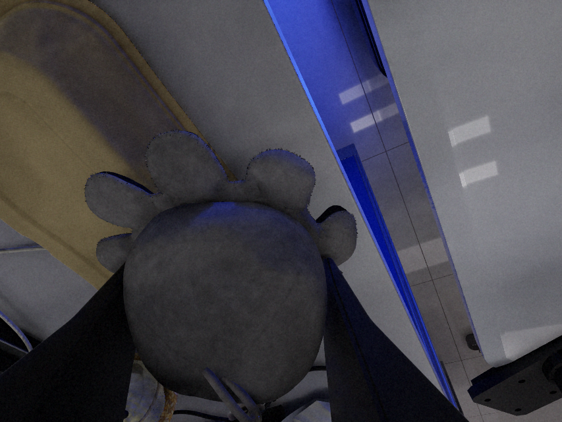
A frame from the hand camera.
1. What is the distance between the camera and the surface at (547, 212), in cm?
22.8 cm
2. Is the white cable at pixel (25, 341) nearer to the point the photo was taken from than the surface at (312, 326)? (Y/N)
N
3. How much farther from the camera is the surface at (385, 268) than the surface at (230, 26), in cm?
9.5 cm
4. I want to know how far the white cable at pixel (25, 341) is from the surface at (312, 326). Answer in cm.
31.2 cm
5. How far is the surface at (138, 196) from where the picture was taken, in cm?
10.3 cm
